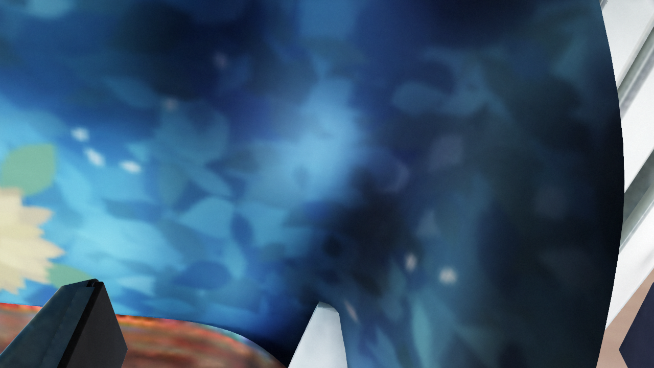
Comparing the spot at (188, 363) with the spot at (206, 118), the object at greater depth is the spot at (188, 363).
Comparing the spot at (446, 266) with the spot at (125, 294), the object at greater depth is the spot at (125, 294).
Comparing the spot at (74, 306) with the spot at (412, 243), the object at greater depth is the spot at (412, 243).
